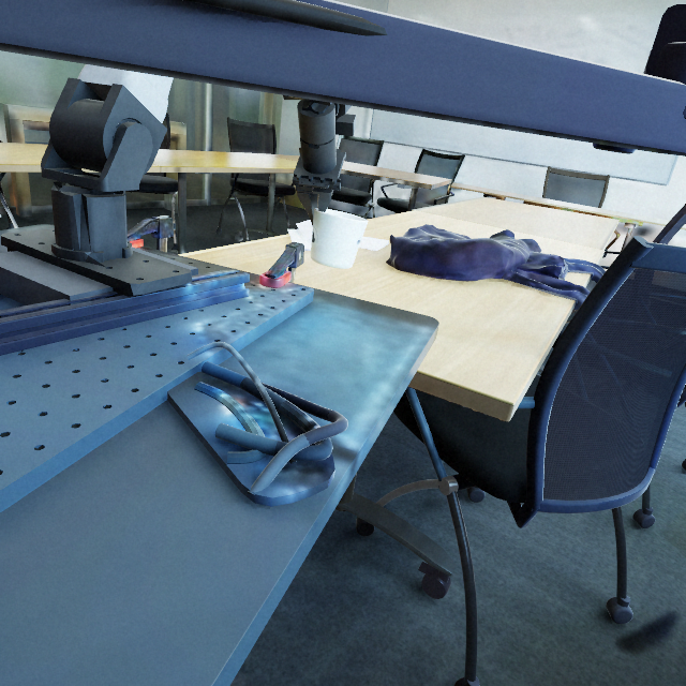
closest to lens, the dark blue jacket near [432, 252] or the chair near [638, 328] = The chair
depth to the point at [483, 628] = 121 centimetres
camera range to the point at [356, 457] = 34 centimetres
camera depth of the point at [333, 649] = 112 centimetres
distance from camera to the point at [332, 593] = 125 centimetres
